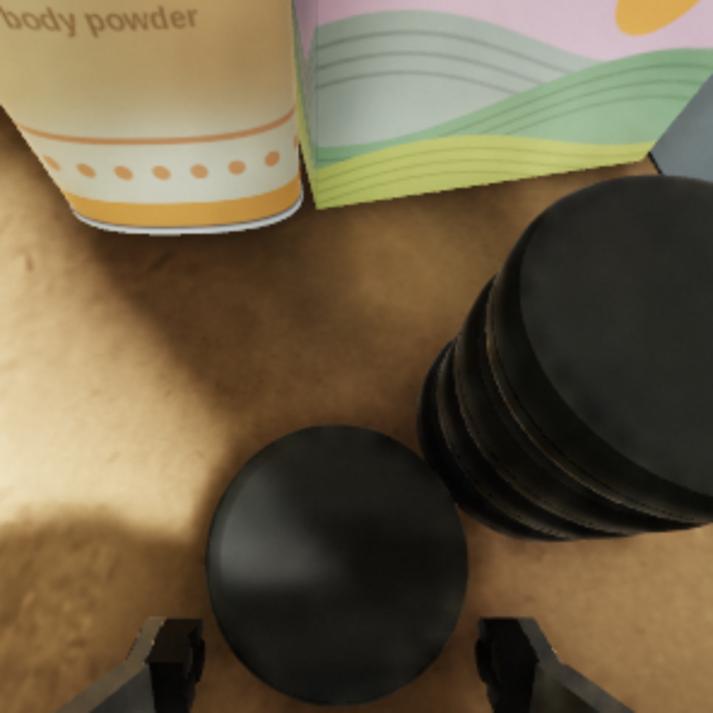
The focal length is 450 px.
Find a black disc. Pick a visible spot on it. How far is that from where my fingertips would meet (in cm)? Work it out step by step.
Where the fingertips would meet: at (340, 632), depth ≈ 13.1 cm
Black disc: at (299, 552), depth ≈ 12.9 cm
Forward = object depth - fingertip depth = 12.9 - 13.1 = -0.2 cm
Right of the fingertips ≈ -1.2 cm
Down from the fingertips ≈ -2.4 cm
Total distance = √(forward² + right² + down²) = √((-0.2)² + (-1.2)² + (-2.4)²) = 2.7 cm
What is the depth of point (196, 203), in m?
0.18
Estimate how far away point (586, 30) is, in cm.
15.0
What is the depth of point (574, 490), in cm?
9.8
